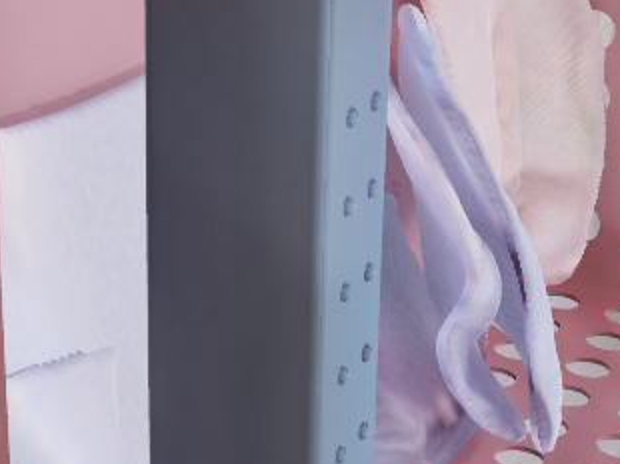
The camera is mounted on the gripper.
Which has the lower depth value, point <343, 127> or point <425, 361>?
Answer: point <343, 127>
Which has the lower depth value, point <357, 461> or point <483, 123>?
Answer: point <357, 461>
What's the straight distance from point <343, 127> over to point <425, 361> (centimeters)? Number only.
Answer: 23.3
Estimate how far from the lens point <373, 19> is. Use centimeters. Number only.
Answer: 11.3
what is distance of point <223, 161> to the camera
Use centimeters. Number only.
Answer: 11.4
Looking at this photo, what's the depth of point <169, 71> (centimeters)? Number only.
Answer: 11.4
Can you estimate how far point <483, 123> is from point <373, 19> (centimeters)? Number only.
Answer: 24.8
